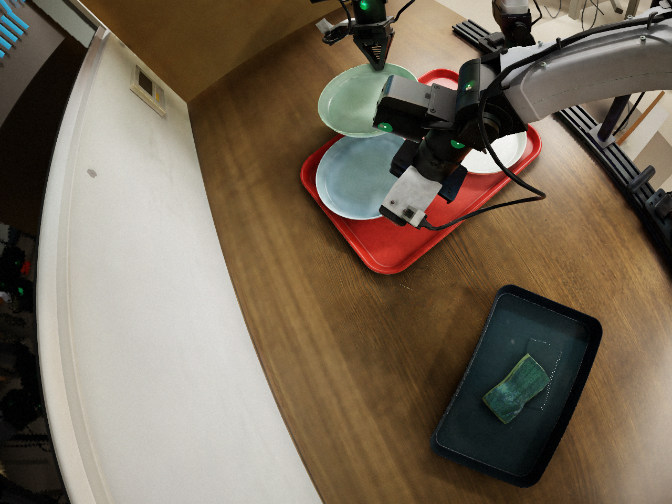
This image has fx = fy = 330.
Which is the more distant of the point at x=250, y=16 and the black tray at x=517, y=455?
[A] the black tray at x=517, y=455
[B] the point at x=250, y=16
B

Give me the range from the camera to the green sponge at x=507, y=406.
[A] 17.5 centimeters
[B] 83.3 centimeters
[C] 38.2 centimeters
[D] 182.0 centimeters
C

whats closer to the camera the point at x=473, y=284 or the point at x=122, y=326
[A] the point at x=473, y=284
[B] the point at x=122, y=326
B

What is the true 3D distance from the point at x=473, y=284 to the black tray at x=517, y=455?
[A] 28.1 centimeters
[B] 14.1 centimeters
A

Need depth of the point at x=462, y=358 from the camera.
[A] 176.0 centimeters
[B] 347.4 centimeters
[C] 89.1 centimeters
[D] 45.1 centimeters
D

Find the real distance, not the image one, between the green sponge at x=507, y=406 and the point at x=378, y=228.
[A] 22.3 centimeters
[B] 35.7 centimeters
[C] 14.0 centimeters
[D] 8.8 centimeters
B

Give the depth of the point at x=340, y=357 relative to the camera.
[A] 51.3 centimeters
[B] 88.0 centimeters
A

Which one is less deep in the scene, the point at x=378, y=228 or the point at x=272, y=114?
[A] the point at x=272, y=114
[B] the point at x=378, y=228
B

